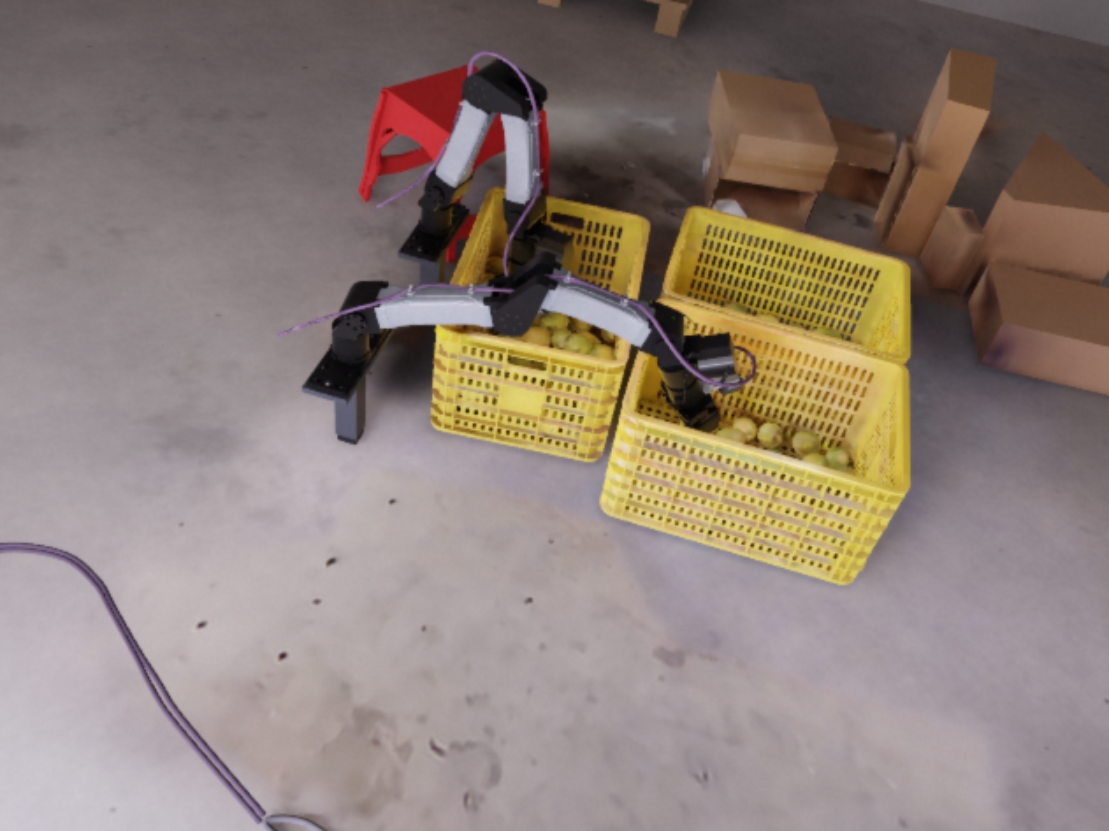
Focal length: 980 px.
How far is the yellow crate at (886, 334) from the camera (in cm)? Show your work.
True span ≈ 49.2 cm
Edges: (673, 249), (910, 314)
Span in pixels = √((910 − 673)² + (314 − 249)²) = 246 px
Depth = focal length × true span ÷ span in pixels = 980 × 49.2 ÷ 246 = 196.0 cm
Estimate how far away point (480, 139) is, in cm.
184.8
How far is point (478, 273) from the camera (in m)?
2.085
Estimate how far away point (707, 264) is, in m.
2.222
